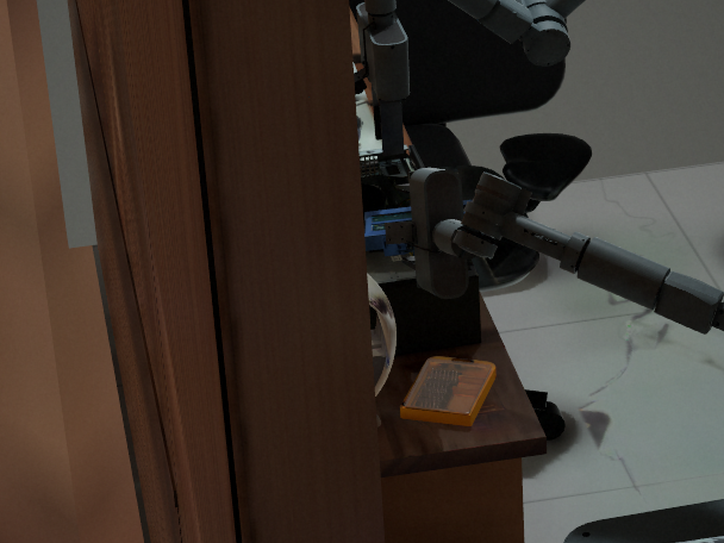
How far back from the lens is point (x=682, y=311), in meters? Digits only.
2.91

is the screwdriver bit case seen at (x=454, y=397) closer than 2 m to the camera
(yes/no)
No.

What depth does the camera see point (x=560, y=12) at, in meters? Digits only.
3.59

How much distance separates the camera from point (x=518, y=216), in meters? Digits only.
2.98

